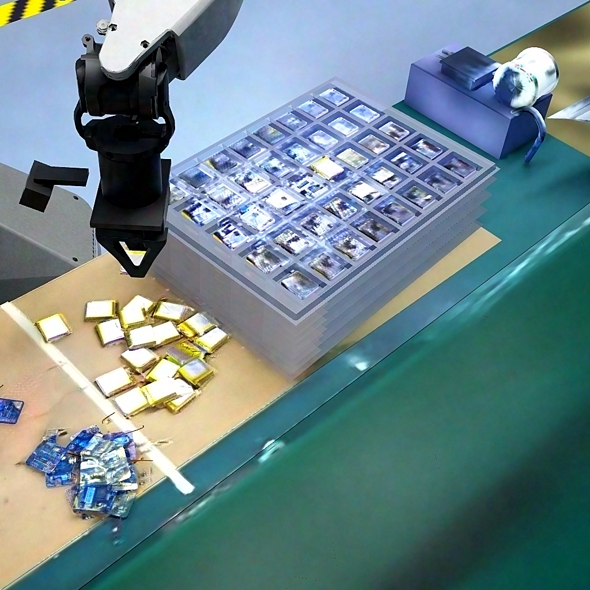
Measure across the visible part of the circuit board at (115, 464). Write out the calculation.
True size ≈ 3.2 cm
Edges: (112, 450), (120, 481)
Size in pixels = sqrt((120 - 112)^2 + (481 - 450)^2) = 32 px
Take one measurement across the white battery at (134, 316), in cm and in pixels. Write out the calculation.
True size ≈ 3.2 cm
Edges: (119, 321), (146, 313)
Size in pixels = sqrt((146 - 119)^2 + (321 - 313)^2) = 28 px
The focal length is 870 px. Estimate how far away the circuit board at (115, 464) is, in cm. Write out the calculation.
Distance = focal length * true size / size in pixels = 870 * 3.2 / 32 = 87.0 cm
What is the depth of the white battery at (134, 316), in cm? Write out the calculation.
Distance = focal length * true size / size in pixels = 870 * 3.2 / 28 = 99.4 cm
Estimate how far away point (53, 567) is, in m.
0.80
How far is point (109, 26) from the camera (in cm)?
71.3
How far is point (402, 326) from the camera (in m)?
1.04
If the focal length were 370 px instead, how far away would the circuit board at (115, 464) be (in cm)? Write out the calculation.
Distance = focal length * true size / size in pixels = 370 * 3.2 / 32 = 37.0 cm
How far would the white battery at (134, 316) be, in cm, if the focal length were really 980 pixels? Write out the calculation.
Distance = focal length * true size / size in pixels = 980 * 3.2 / 28 = 112.0 cm
